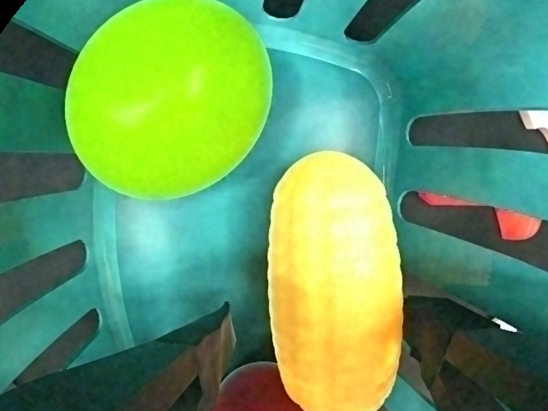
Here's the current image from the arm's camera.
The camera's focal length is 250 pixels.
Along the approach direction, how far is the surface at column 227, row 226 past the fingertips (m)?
That'd be 0.019 m.
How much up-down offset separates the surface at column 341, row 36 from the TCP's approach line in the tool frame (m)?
I'd say 0.096 m up.
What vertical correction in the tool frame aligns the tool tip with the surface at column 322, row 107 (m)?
A correction of 0.067 m up.
